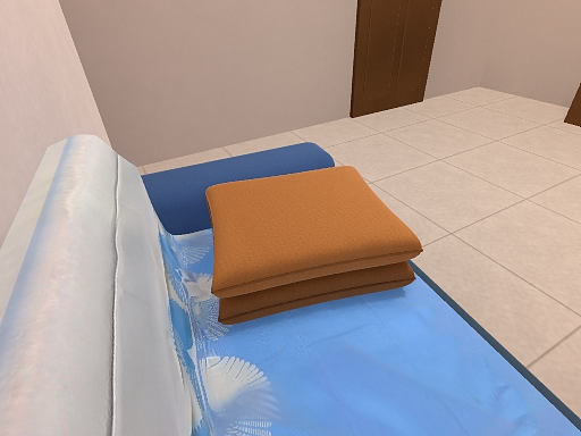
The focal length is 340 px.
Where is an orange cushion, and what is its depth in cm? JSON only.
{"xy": [303, 239], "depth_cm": 78.1}
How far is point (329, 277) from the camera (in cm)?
82.5
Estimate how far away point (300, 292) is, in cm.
81.4
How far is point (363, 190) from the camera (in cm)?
95.3
